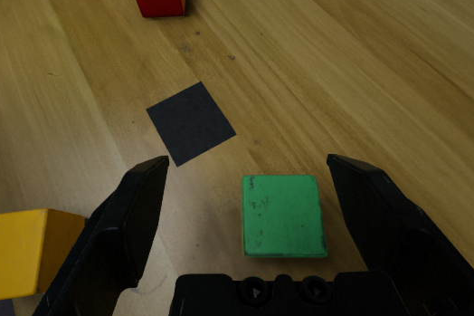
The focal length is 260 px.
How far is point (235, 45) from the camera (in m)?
0.233
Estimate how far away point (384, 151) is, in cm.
18.7
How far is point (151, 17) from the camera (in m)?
0.250
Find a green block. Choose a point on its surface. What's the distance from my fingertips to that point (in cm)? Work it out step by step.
Where the fingertips would meet: pixel (247, 159), depth ≈ 12.6 cm
Green block: pixel (265, 214), depth ≈ 13.4 cm
Ahead = object depth − fingertip depth = 13.4 − 12.6 = 0.8 cm
Right of the fingertips ≈ 1.0 cm
Down from the fingertips ≈ 2.9 cm
Total distance = √(ahead² + right² + down²) = √(0.8² + 1.0² + 2.9²) = 3.2 cm
